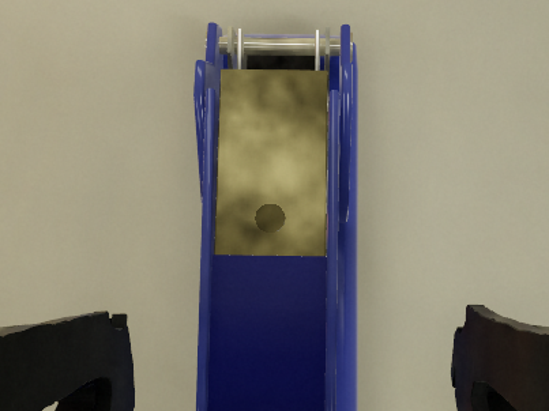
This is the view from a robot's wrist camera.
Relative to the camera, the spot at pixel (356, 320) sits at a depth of 0.14 metres.
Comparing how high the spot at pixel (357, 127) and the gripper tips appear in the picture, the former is higher.
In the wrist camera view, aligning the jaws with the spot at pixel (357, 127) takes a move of 0.01 metres right and 0.03 metres up.
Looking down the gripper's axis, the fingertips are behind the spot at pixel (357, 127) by 0.04 metres.
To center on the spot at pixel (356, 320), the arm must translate right.
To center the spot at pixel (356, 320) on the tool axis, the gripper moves 0.01 metres right and 0.01 metres down.
